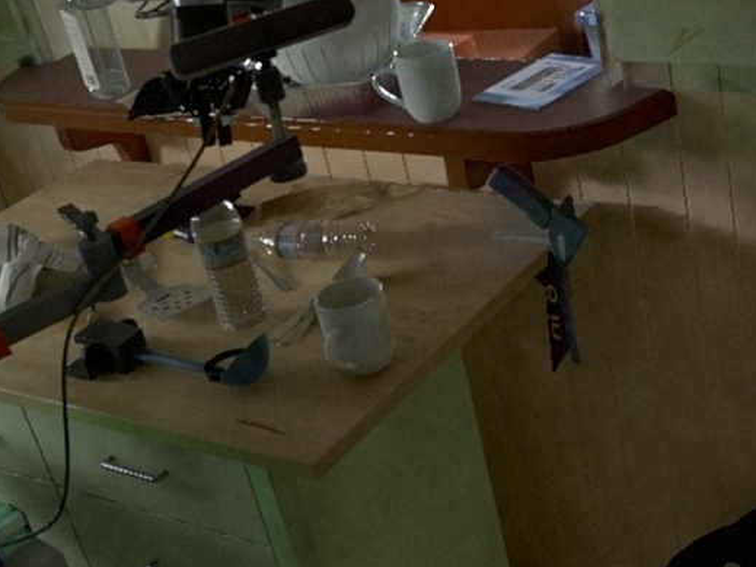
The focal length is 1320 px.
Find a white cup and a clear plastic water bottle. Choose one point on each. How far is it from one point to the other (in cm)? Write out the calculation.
White cup: pixel (369, 343), depth ~ 156.7 cm
Clear plastic water bottle: pixel (216, 239), depth ~ 167.8 cm
Offset across the image ~ 24.3 cm
Depth offset = 167.8 - 156.7 = 11.1 cm
Distance = sqrt(offset across the image**2 + depth offset**2) = sqrt(24.3**2 + 11.1**2) = 26.7 cm
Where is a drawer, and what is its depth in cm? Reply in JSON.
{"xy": [136, 541], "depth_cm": 182.2}
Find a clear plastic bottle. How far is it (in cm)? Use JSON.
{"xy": [354, 233], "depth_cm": 185.0}
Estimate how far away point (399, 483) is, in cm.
179.7
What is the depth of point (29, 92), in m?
2.34
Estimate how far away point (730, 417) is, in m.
2.05
